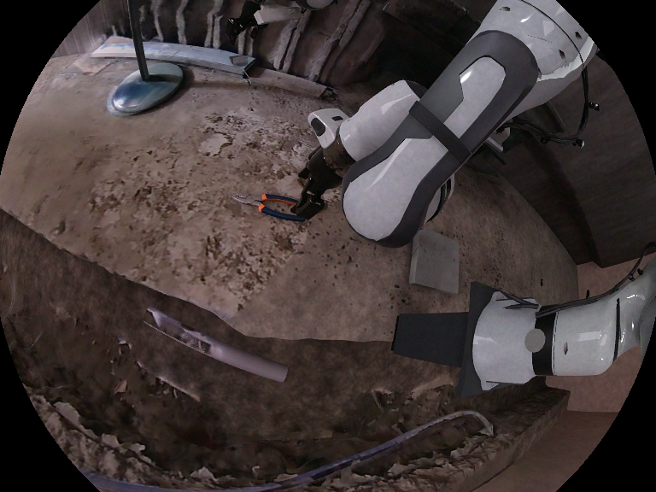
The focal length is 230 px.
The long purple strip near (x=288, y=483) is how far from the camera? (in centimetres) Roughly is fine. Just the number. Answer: 45
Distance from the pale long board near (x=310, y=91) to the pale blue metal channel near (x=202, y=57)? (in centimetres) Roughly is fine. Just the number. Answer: 44
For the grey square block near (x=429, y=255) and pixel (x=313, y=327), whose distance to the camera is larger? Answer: grey square block near (x=429, y=255)
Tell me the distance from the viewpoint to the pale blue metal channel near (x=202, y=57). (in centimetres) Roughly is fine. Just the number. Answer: 56
